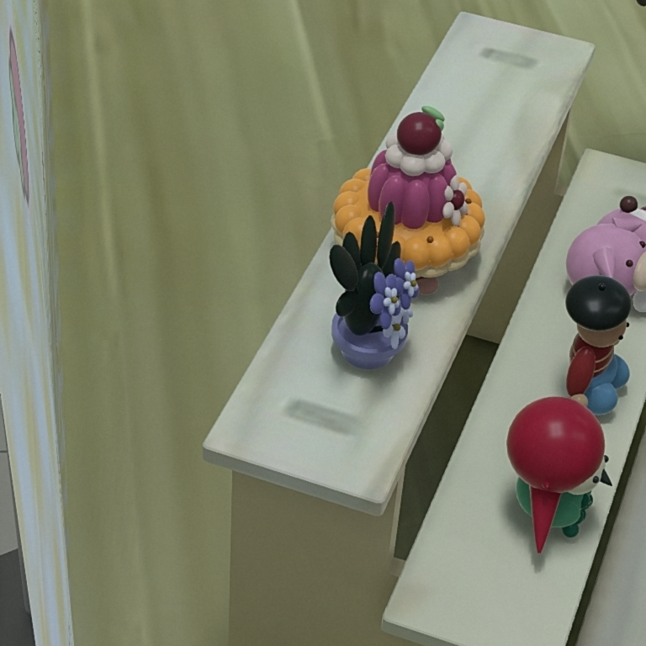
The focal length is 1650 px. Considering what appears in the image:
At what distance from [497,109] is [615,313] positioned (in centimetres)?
12.3

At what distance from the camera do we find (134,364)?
2.658 ft

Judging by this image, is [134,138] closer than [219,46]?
Yes

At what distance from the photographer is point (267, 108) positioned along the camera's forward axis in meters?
0.97

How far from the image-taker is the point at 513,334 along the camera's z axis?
0.68 m

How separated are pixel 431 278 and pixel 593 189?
176mm

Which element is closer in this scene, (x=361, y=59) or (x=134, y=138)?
(x=134, y=138)

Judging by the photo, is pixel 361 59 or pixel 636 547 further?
pixel 361 59

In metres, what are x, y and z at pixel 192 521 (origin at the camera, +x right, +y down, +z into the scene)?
(-0.059, 0.089, 0.739)

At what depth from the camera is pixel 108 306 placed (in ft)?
2.75

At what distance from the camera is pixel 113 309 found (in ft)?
2.75

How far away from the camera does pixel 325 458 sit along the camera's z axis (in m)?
0.55

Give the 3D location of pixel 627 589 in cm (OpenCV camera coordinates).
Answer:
(12.3, 10.7, 66.2)

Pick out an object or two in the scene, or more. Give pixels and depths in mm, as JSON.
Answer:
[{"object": "red headed figurine", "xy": [557, 426], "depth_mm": 574}, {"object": "boy figurine", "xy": [590, 296], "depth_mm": 621}]

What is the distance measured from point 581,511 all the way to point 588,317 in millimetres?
73

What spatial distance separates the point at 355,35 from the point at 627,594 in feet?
1.58

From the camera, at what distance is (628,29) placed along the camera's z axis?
3.460 ft

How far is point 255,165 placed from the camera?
0.93 meters
